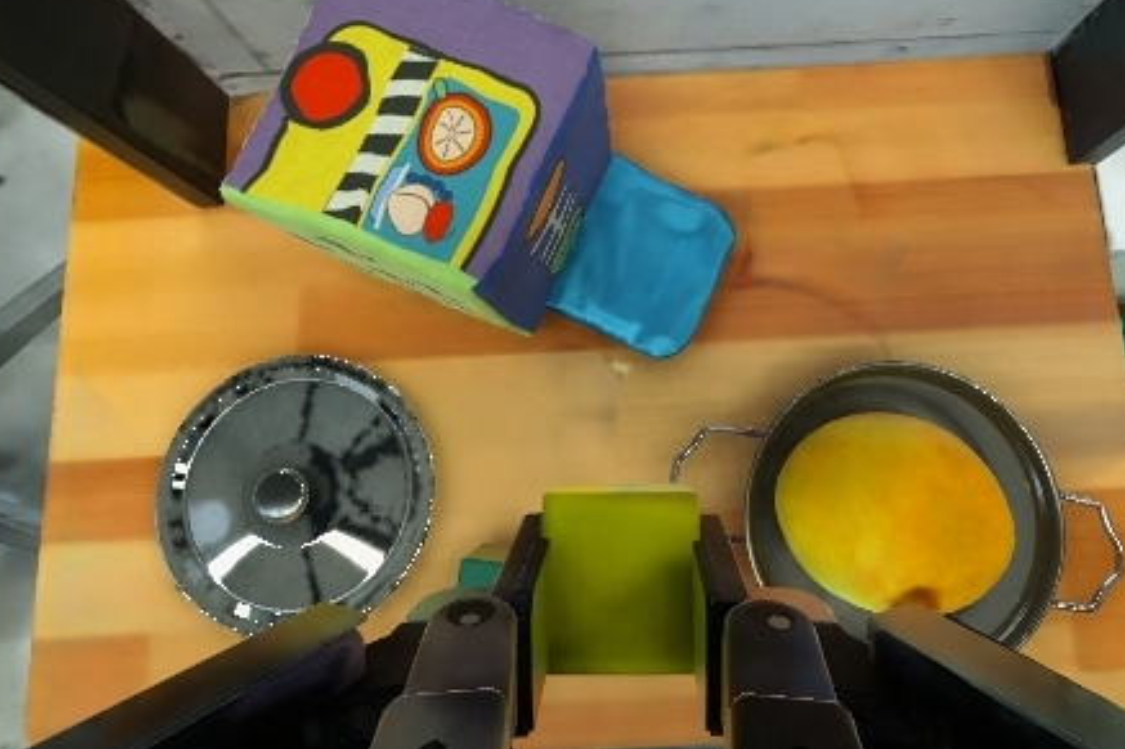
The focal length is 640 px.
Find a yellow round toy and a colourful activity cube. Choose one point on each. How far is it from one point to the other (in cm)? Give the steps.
Yellow round toy: pixel (871, 505), depth ≈ 17.5 cm
Colourful activity cube: pixel (508, 184), depth ≈ 16.3 cm
Difference in the image plane ≈ 12.9 cm
Depth difference = 17.5 - 16.3 = 1.2 cm
Distance = √(difference in the image plane² + depth difference²) = √(12.9² + 1.2²) = 13.0 cm
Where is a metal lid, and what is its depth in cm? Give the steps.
Location: (253, 459)
Edge pixels: (154, 518), (432, 464)
Size in the image = √((432 - 154)² + (518 - 464)²) = 283 px
Physical size ≈ 9.9 cm
Depth = focal length × physical size / size in the image = 640 × 9.9 / 283 = 22.4 cm
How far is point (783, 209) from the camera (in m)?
0.248
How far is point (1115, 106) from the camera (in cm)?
22.5
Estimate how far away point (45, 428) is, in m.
0.804
